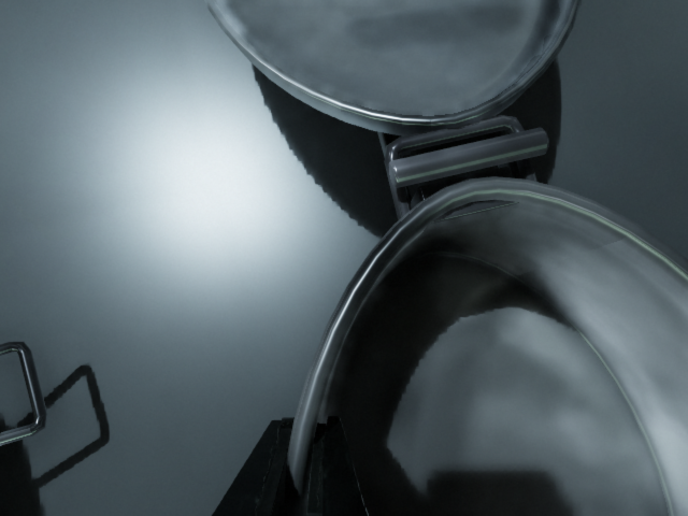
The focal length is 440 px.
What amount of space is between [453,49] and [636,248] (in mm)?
65

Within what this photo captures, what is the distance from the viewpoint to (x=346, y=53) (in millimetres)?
117

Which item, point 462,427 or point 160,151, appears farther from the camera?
point 160,151

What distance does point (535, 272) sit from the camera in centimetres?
13.7

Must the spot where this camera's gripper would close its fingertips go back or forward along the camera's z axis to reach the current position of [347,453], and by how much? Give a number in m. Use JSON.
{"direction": "back", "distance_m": 0.017}

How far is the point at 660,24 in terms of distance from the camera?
17.0 cm

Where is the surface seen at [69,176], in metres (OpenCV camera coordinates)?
(-0.100, -0.030, 0.160)

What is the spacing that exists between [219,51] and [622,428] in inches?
7.61

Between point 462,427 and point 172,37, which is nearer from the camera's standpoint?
point 462,427

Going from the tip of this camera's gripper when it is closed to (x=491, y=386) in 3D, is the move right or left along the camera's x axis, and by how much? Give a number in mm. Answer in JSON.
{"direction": "right", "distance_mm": 57}

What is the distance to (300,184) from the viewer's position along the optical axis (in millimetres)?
160

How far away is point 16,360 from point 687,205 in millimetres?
242

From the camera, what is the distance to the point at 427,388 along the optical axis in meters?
0.143

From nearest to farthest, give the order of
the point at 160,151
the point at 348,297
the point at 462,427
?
the point at 348,297, the point at 462,427, the point at 160,151

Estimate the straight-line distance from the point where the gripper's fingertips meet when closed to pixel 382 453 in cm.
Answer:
4.8

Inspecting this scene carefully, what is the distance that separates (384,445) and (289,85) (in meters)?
0.110

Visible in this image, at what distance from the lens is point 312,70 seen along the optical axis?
4.51 inches

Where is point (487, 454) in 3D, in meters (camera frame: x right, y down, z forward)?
(0.046, 0.062, 0.140)

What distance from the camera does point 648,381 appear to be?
128 millimetres

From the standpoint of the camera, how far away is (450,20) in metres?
0.120

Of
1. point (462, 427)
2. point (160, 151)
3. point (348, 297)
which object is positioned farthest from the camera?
point (160, 151)

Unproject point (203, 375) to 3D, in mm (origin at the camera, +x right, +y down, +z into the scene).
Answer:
(-47, 40, 149)

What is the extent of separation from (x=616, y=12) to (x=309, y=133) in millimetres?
129

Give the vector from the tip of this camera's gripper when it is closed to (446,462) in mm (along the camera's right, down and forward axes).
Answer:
(41, 23, 38)

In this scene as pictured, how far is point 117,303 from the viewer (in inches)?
6.02

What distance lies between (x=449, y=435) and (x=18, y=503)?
141 mm

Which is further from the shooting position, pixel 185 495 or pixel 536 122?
pixel 536 122
